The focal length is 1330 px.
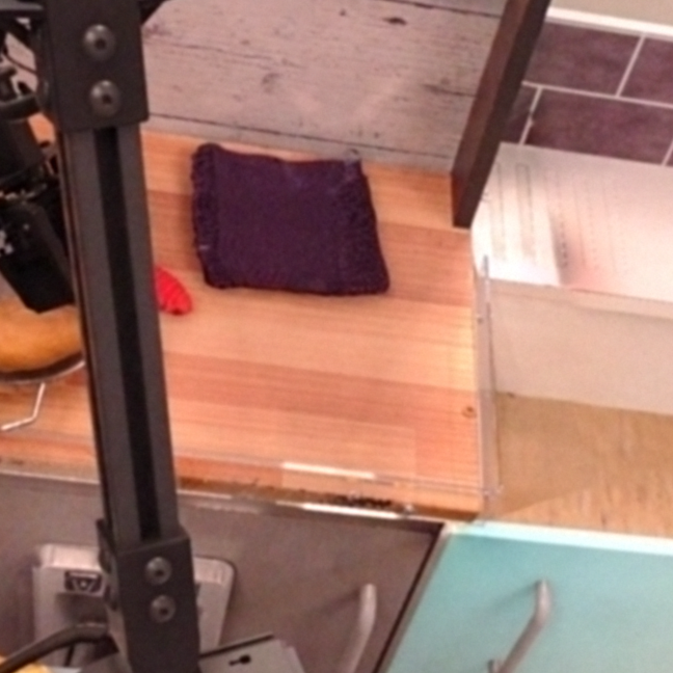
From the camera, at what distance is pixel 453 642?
0.94 metres

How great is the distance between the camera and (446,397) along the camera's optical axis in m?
0.73

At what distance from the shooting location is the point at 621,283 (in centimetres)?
81.4

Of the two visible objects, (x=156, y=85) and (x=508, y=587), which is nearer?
(x=156, y=85)

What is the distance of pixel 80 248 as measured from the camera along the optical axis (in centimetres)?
36.6

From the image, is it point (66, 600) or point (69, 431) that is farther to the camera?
point (66, 600)

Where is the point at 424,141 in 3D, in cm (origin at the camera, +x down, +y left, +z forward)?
(-11.9, -5.4, 82.9)

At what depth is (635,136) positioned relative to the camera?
87.1 cm

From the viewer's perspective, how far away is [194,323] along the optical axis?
73.9cm

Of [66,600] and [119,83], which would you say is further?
[66,600]

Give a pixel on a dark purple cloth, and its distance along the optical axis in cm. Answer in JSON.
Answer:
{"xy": [261, 195], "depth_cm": 79.3}

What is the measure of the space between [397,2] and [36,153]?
0.755ft

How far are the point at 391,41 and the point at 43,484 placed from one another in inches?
12.53

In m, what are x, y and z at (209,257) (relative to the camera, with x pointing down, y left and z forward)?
(-0.045, 0.072, 0.756)

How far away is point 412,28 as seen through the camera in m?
0.77

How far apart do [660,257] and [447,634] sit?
0.30 metres

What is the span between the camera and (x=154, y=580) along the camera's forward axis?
40.3 centimetres

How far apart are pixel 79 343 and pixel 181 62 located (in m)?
0.20
